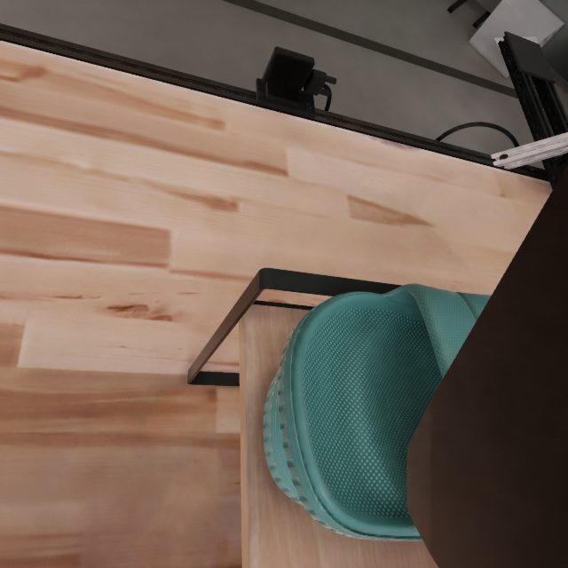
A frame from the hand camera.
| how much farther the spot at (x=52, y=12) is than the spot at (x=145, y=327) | 117.8 cm |
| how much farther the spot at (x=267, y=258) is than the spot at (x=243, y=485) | 23.2 cm |
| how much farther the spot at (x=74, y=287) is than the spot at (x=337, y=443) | 19.8 cm |
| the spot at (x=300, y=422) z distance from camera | 15.5 cm |
